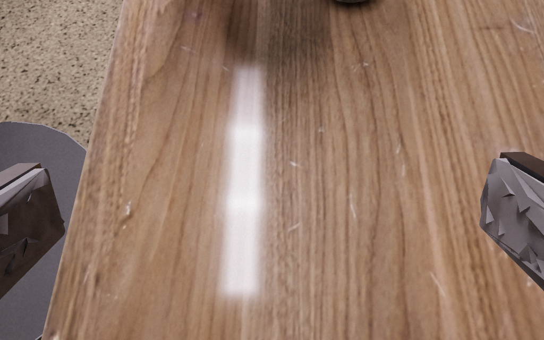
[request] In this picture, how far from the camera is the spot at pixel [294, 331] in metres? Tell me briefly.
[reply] 0.191 m, roughly.
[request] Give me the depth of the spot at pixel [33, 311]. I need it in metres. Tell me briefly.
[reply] Roughly 0.694 m.
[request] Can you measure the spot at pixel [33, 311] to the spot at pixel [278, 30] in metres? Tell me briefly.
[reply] Looks like 0.730 m.
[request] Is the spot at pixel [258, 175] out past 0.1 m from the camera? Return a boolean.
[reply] true
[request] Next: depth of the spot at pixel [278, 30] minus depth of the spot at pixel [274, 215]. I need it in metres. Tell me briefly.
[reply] 0.055 m behind.
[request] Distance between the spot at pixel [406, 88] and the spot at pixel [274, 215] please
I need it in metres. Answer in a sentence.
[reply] My estimate is 0.127 m.
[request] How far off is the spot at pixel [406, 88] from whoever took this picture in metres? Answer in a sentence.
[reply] The depth is 0.248 m.
